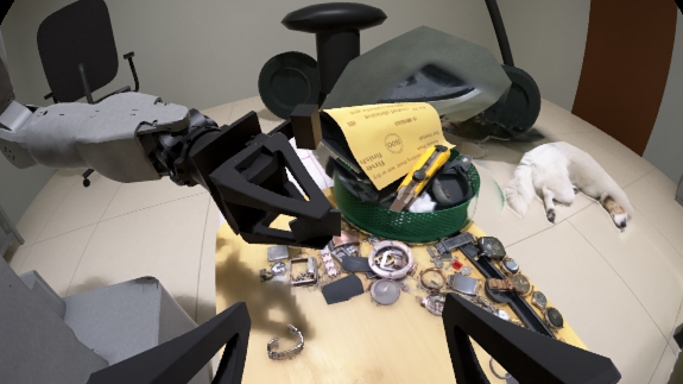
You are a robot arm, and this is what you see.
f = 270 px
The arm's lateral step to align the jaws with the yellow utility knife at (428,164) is 14.0 centimetres to the right.
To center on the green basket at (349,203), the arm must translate right.
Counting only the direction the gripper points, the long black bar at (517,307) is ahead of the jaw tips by 13.6 centimetres.
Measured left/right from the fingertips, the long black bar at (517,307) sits 23.3 centimetres to the right.
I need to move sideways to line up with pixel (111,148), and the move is 26.5 centimetres to the left.
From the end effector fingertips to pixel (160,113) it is 28.1 centimetres.
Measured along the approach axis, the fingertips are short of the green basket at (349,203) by 31.1 centimetres.
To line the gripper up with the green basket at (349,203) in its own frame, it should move 1.0 centimetres to the right and 7.2 centimetres down.
